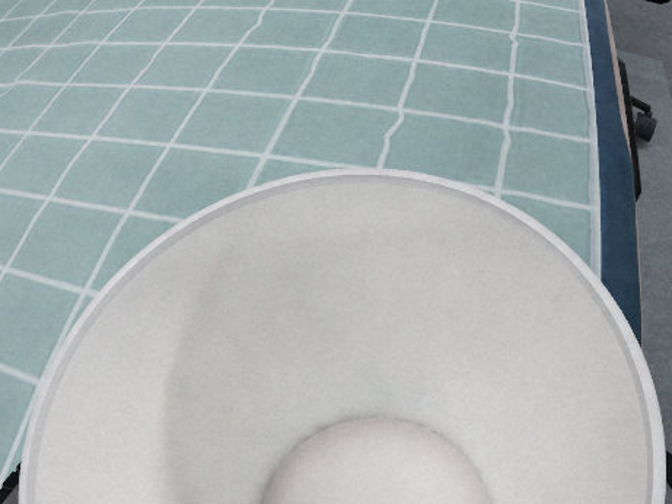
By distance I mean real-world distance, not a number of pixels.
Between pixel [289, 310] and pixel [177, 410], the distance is 1 inch.
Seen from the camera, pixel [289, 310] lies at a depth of 4 inches.
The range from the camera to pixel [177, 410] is 3 inches.
